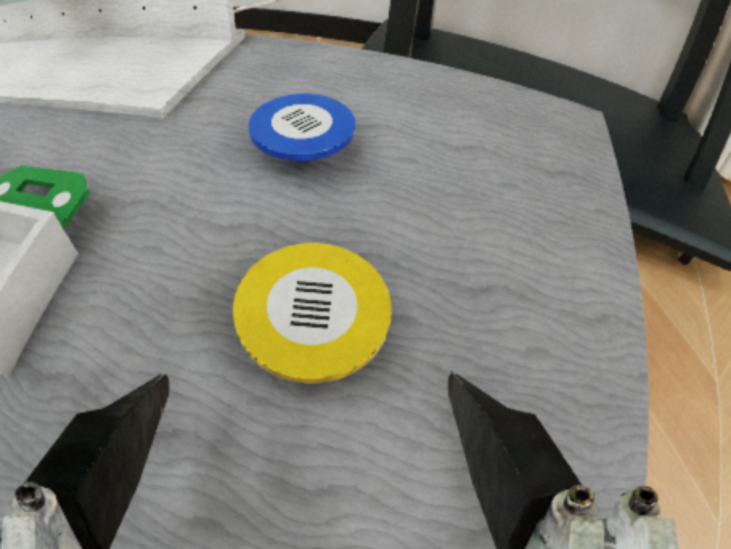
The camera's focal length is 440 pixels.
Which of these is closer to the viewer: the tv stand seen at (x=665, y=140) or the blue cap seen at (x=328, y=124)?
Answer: blue cap
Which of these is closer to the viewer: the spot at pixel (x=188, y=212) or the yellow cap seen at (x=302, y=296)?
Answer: yellow cap seen at (x=302, y=296)
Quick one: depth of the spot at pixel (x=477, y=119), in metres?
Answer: 0.29
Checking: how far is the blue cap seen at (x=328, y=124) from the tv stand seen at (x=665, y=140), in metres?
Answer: 0.71
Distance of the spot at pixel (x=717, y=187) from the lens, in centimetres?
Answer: 58
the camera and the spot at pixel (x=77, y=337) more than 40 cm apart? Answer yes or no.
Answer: No.
